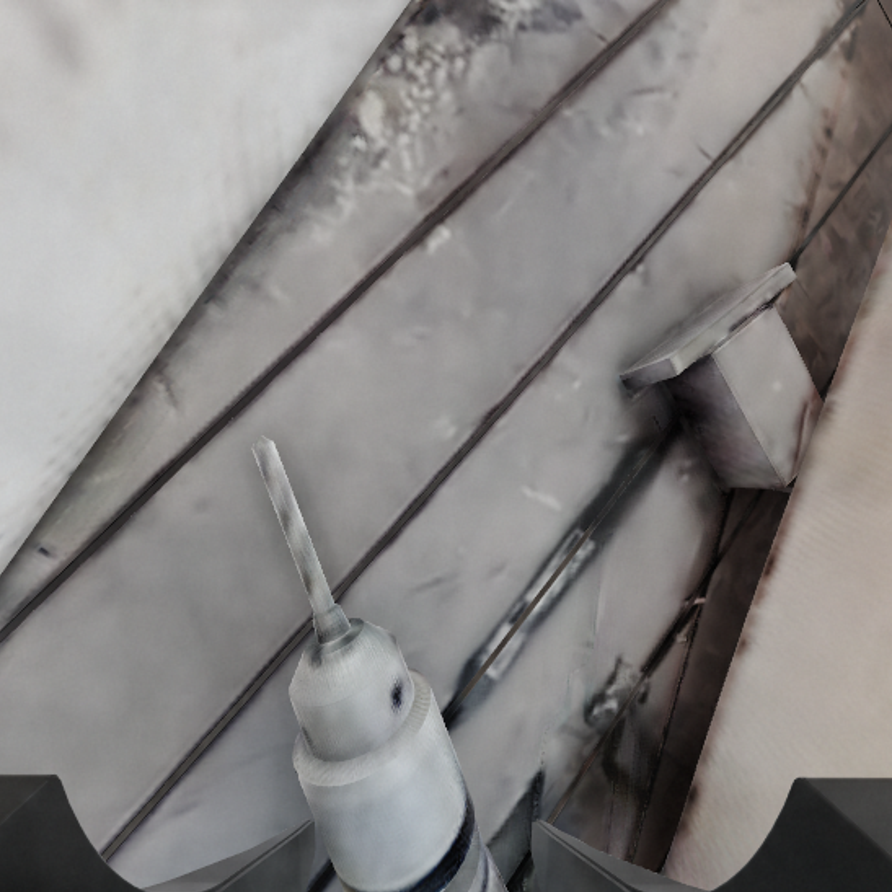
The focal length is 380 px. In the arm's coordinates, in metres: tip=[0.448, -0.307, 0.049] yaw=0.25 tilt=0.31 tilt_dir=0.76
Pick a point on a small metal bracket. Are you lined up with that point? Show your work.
Small metal bracket: pixel (760, 369)
Going straight down, the gripper lands at: (414, 803)
Gap right in the image ≈ 0.148 m
Gap up in the image ≈ 0.158 m
Image right, in the arm's axes = (cos(yaw), sin(yaw)) = (cos(0.25), sin(0.25)) = (0.969, 0.247)
Image up, in the arm's axes = (-sin(yaw), cos(yaw)) = (-0.247, 0.969)
Move = gap right × image right + gap up × image up = 0.148 × (0.969, 0.247) + 0.158 × (-0.247, 0.969) = (0.104, 0.190) m
Goal = tip + move = (0.448, -0.307) + (0.104, 0.190) = (0.552, -0.117) m
Length of the move = √(0.104² + 0.190²) = 0.217 m
Lined up (within 0.02 m)? 0.217 ≥ 0.02, so no
